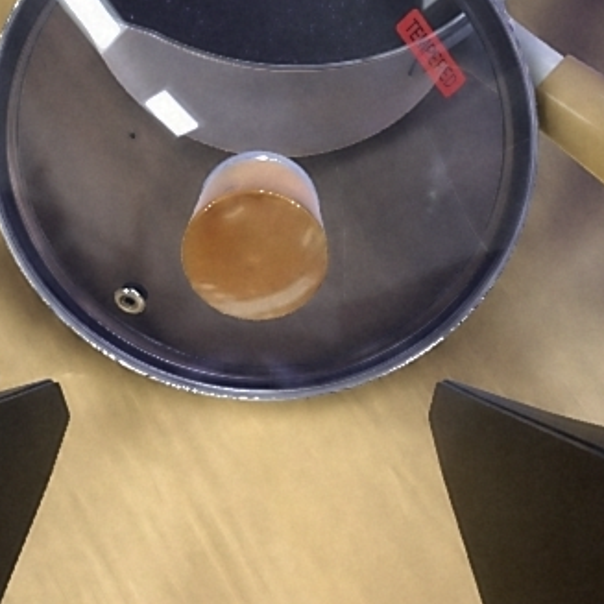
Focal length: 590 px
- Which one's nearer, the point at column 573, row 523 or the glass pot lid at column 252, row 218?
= point at column 573, row 523
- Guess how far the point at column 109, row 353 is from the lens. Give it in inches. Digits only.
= 8.4
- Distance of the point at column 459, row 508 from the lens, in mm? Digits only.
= 110
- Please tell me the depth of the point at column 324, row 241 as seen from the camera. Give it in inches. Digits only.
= 5.5
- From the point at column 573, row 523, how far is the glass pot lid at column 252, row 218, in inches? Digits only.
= 3.5
